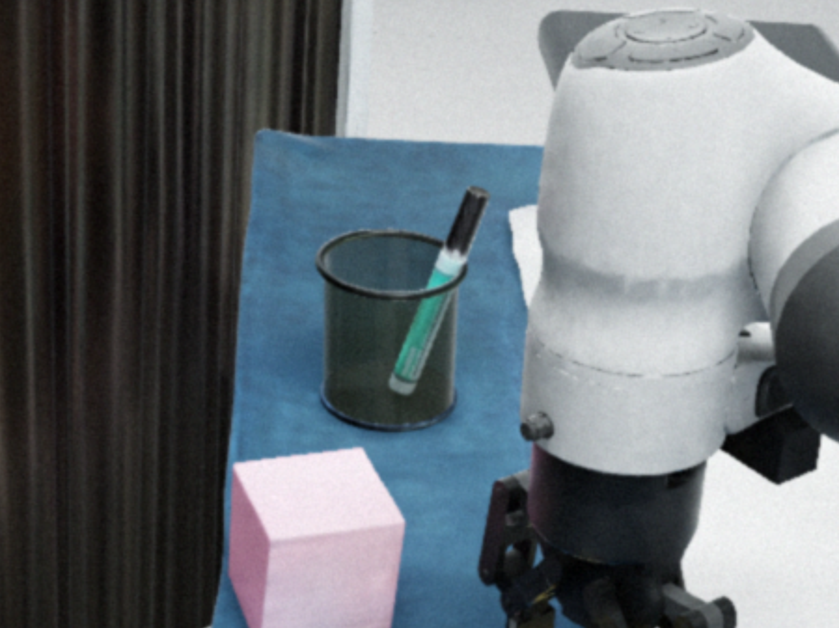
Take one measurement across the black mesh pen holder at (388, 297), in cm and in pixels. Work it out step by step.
Real span ≈ 12.8 cm
Edges: (391, 229), (391, 431)
Span in pixels = 431 − 229 = 202 px
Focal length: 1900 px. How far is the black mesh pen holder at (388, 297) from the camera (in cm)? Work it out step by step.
Distance from the camera = focal length × real span / span in pixels = 1900 × 12.8 / 202 = 120.4 cm
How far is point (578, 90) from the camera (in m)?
0.722
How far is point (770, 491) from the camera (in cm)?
112.4
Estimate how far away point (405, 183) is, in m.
1.487
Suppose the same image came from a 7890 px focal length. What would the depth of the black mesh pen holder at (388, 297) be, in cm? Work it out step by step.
Distance from the camera = focal length × real span / span in pixels = 7890 × 12.8 / 202 = 500.0 cm
